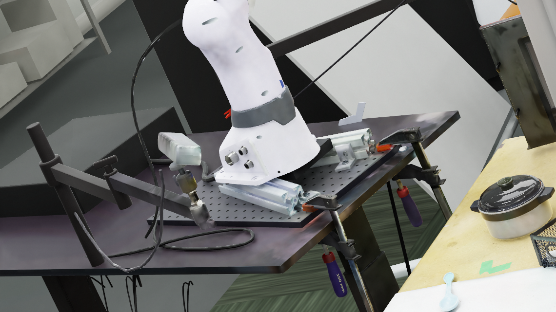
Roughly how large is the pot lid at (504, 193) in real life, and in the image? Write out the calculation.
Real span ≈ 12.2 cm
Endpoints: (477, 203), (542, 181)
Span in pixels = √((542 − 477)² + (203 − 181)²) = 69 px
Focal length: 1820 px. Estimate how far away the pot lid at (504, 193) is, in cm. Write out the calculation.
Distance = focal length × real span / span in pixels = 1820 × 12.2 / 69 = 321.8 cm
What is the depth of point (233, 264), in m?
3.312
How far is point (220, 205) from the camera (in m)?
3.596
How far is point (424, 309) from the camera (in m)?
3.115
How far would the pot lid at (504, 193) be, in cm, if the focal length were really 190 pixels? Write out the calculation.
Distance = focal length × real span / span in pixels = 190 × 12.2 / 69 = 33.6 cm
